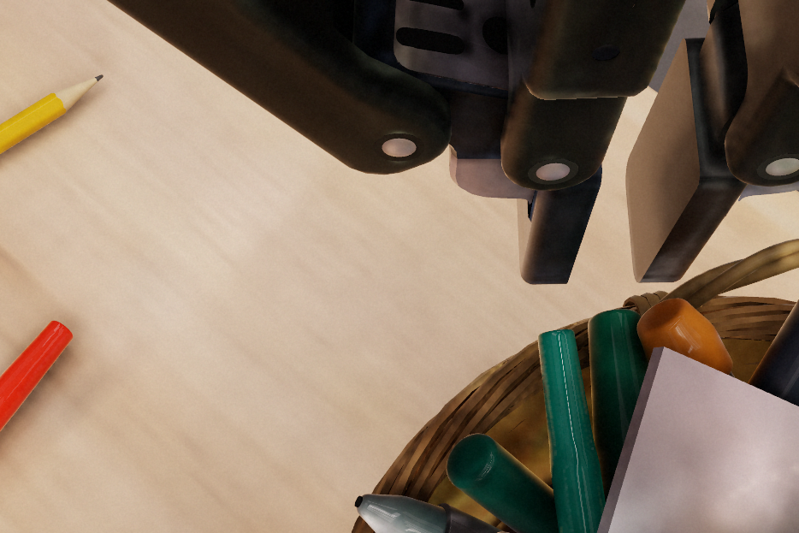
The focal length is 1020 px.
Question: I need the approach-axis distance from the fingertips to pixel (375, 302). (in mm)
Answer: About 141 mm.

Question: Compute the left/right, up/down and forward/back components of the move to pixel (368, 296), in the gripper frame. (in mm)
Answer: In the gripper's own frame, the offset from the fingertips to pixel (368, 296) is 42 mm to the left, 44 mm up and 141 mm forward.

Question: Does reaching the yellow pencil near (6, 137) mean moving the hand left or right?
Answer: For the yellow pencil near (6, 137), it's left.

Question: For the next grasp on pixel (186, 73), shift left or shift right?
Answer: Pixel (186, 73)? left.

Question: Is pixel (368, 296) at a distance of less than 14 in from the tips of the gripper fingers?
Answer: yes

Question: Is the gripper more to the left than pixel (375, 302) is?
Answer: no

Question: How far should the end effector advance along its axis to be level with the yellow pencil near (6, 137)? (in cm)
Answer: About 12.4 cm along the axis.

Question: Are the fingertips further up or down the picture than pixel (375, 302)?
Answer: In the picture, the fingertips appear further up.

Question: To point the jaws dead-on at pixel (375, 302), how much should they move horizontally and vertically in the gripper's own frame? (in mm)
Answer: To center pixel (375, 302) on the tool axis, the gripper moves 39 mm to the left and 42 mm up.

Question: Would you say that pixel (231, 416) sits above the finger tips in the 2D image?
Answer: No.

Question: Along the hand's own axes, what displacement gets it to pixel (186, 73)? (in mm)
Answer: It's 103 mm to the left, 128 mm up and 143 mm forward.

